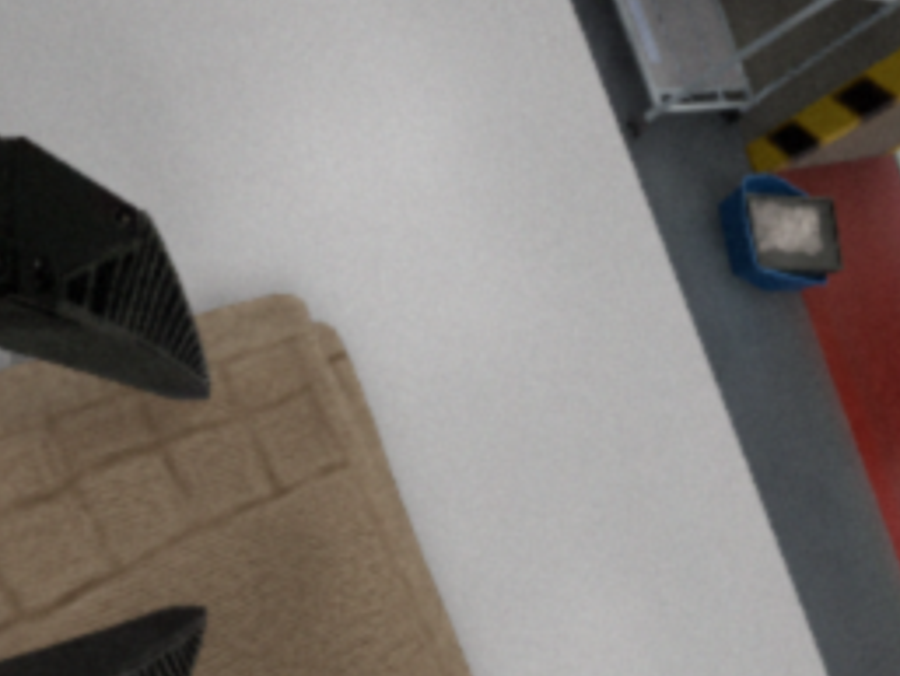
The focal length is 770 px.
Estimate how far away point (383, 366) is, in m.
0.315
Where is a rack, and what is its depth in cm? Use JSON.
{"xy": [677, 5], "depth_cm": 176.8}
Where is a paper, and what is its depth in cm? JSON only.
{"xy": [800, 225], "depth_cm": 182.4}
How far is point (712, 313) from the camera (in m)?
1.754
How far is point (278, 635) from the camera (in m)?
0.257
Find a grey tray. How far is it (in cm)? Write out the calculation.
Location: (824, 204)
Edge pixels: (794, 197), (794, 275)
Size in the image = 275 - 197 = 78 px
Actual size ≈ 19.5 cm
Depth = focal length × actual size / size in the image = 770 × 19.5 / 78 = 192.5 cm
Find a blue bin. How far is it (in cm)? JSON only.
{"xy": [733, 236], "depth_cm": 179.2}
